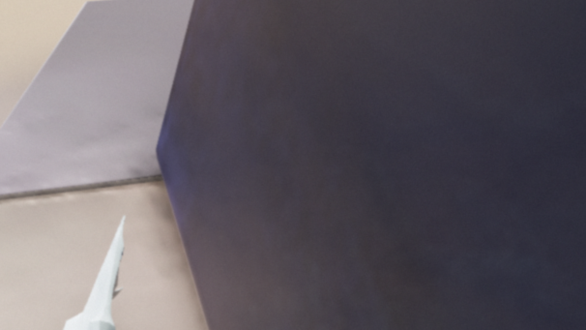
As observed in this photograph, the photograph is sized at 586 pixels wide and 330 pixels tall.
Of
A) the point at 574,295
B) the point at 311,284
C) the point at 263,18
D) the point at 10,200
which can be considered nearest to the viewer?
the point at 574,295

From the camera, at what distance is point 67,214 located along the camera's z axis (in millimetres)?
1045

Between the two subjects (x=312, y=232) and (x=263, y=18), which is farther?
(x=263, y=18)

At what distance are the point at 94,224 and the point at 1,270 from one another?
0.049 meters

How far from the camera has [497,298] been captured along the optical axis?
0.746 m

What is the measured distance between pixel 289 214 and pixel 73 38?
0.250 meters

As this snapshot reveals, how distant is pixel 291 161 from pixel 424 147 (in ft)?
0.387

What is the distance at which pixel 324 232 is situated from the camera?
883mm

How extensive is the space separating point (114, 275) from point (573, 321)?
10.14 inches

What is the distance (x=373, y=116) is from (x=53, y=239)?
0.693 feet

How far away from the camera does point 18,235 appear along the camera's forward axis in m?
1.027

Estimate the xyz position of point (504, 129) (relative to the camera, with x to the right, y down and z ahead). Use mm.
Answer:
(52, -9, 753)

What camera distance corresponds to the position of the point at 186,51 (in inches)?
41.36

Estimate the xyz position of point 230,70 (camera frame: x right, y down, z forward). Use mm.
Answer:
(-20, -31, 994)

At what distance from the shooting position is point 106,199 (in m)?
1.059

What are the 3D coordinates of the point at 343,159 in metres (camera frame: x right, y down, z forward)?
(0.015, -0.002, 0.872)

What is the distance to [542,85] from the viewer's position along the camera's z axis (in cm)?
73.1

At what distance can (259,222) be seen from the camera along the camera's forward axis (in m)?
0.946

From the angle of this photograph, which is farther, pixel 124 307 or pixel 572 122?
pixel 124 307

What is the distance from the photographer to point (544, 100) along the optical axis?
729mm

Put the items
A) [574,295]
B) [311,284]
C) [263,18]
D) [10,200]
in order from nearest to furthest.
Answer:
[574,295], [311,284], [263,18], [10,200]

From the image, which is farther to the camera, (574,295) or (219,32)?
(219,32)

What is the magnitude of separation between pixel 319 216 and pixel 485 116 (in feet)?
0.434
